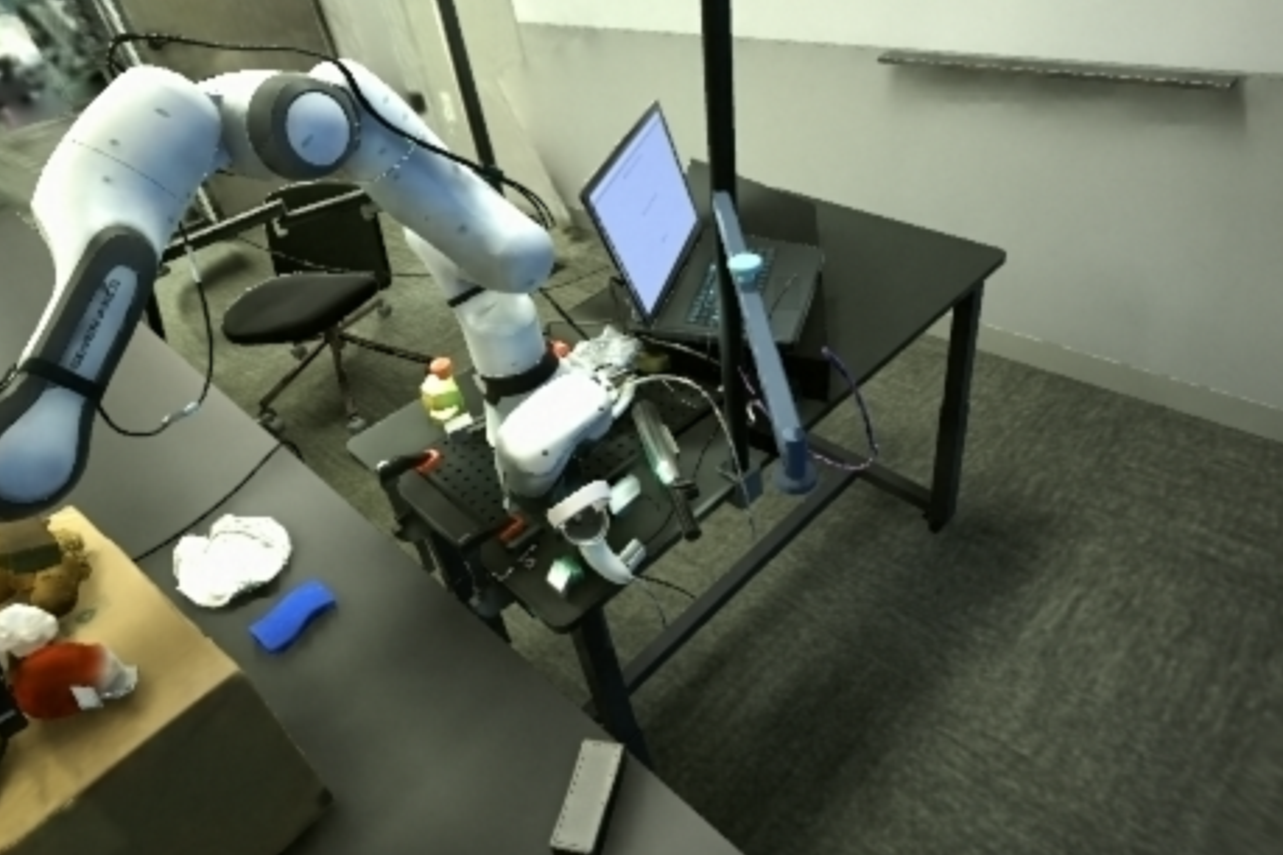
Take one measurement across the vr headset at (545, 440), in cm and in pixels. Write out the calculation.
Physical size ~ 18.9 cm
Edges: (503, 490), (595, 383)
Apparent size = sqrt((595 - 503)**2 + (490 - 383)**2) = 141 px
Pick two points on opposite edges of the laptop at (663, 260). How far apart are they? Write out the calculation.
Physical size ~ 36.2 cm
Edges: (616, 145), (698, 343)
Apparent size = sqrt((698 - 616)**2 + (343 - 145)**2) = 214 px
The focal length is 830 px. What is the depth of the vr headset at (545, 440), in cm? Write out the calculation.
Depth = focal length * physical size / apparent size = 830 * 18.9 / 141 = 111.3 cm
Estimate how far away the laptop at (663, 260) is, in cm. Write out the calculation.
Depth = focal length * physical size / apparent size = 830 * 36.2 / 214 = 140.4 cm
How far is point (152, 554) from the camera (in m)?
1.400
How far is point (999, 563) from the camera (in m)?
2.029
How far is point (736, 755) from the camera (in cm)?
172.6
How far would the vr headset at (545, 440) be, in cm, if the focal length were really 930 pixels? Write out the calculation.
Depth = focal length * physical size / apparent size = 930 * 18.9 / 141 = 124.7 cm
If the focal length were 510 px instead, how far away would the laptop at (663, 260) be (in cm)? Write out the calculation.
Depth = focal length * physical size / apparent size = 510 * 36.2 / 214 = 86.3 cm
